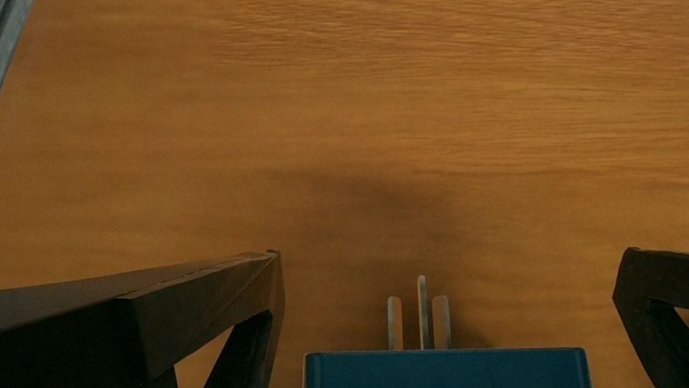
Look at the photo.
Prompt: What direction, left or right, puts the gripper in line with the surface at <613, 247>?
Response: Right

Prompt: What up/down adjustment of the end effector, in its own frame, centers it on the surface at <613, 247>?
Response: Down by 19 mm

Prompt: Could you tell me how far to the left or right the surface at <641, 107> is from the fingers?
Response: Right by 92 mm

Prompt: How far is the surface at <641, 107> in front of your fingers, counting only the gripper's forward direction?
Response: ~96 mm

